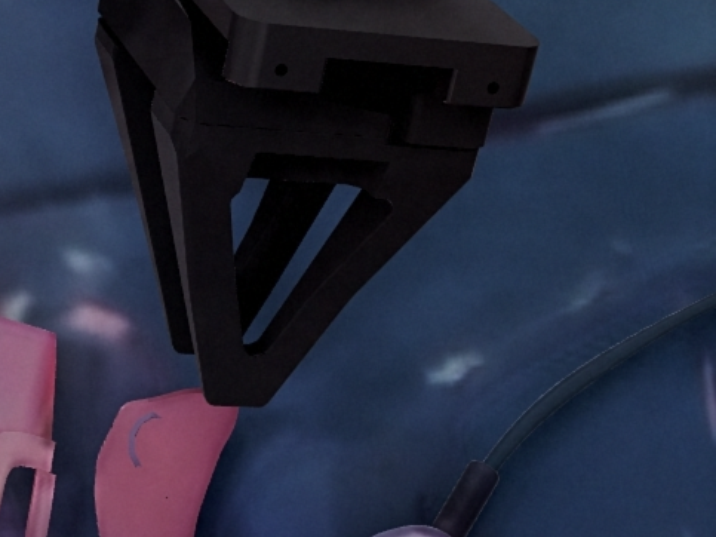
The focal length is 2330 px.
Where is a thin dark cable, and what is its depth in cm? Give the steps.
Location: (531, 414)
Endpoints: (483, 460), (695, 301)
Size in pixels = sqrt((695 - 483)^2 + (460 - 301)^2) = 265 px
Actual size ≈ 6.7 cm
Distance = focal length * actual size / size in pixels = 2330 * 6.7 / 265 = 58.9 cm
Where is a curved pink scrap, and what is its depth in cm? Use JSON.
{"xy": [138, 518], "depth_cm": 54.8}
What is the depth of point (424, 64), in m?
0.452
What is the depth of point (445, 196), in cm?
48.9
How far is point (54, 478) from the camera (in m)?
0.555
